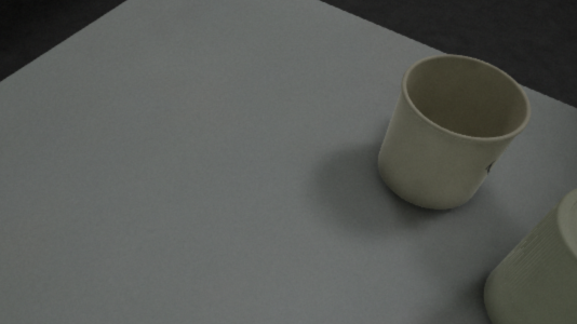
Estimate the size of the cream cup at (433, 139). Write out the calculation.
Physical span: about 12.2 cm
Edge pixels: (393, 192), (492, 64)
Span in pixels = sqrt((492 - 393)^2 + (192 - 64)^2) = 162 px
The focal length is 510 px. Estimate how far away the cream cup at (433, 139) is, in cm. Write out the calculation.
Depth = focal length * physical span / span in pixels = 510 * 12.2 / 162 = 38.4 cm
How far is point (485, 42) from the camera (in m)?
1.836
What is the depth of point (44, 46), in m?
1.650
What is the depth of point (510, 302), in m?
0.338
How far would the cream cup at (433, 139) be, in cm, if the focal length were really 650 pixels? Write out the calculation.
Depth = focal length * physical span / span in pixels = 650 * 12.2 / 162 = 49.0 cm
